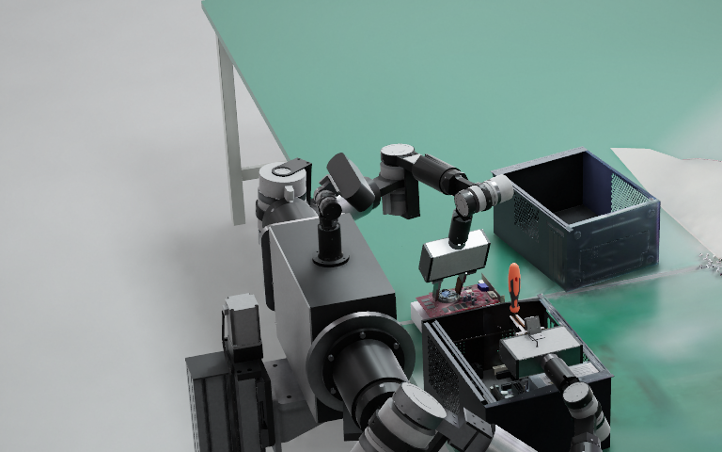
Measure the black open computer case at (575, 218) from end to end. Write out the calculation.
True span ≈ 39.0 cm
Endpoints: (501, 239), (655, 197)
Span in the image = √((655 - 501)² + (239 - 197)²) = 160 px
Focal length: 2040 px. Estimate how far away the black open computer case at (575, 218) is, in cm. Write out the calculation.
Depth = focal length × true span / span in the image = 2040 × 39.0 / 160 = 497.2 cm
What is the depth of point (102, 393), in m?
5.732
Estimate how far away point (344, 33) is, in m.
6.004
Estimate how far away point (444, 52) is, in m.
5.851
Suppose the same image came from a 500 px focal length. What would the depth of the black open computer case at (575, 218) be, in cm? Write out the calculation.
Depth = focal length × true span / span in the image = 500 × 39.0 / 160 = 121.9 cm
